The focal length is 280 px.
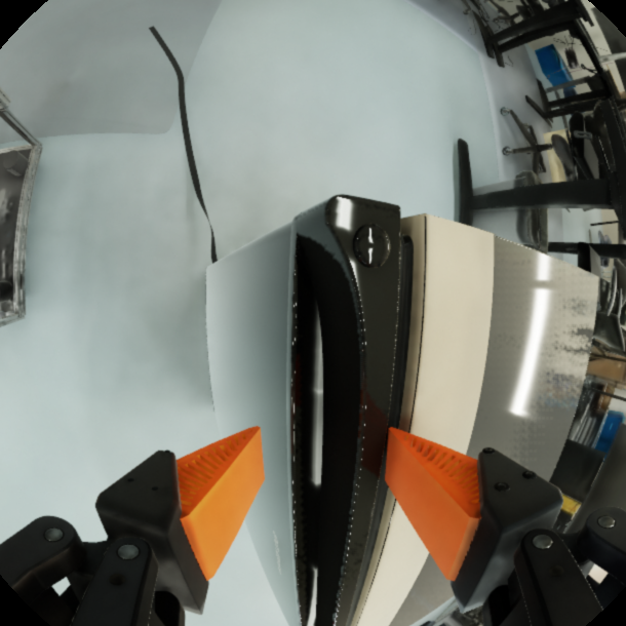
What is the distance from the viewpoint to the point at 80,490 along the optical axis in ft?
2.253

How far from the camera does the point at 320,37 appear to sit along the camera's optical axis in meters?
0.829

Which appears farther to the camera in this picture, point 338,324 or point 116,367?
point 116,367

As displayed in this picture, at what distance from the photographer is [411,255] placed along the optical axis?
0.097 m

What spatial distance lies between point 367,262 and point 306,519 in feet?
0.438

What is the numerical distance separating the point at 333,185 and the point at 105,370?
3.296 ft

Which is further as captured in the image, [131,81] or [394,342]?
[131,81]

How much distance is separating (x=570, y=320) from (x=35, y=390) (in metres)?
1.277

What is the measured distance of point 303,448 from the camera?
116 mm

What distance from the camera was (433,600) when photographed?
19.2 centimetres

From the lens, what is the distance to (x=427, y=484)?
2.61 inches

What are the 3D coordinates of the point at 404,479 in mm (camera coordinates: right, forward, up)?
(31, 82, -57)

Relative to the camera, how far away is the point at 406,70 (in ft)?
3.360

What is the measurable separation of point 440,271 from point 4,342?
1177 millimetres

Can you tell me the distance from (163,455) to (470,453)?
0.491ft

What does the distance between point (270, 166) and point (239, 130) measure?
0.170 metres

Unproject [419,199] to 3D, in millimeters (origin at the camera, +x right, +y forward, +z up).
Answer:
(469, 1129, 502)

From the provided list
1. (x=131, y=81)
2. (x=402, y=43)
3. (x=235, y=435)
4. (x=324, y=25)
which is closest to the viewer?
(x=235, y=435)

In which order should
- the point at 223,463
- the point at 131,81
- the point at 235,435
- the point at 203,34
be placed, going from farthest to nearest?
the point at 203,34, the point at 131,81, the point at 235,435, the point at 223,463

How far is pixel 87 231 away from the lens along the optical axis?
2.133 feet

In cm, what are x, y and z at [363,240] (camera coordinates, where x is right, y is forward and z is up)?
(1.5, 7.9, 2.1)

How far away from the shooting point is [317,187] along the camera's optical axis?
93.5 centimetres

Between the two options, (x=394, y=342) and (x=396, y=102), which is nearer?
(x=394, y=342)
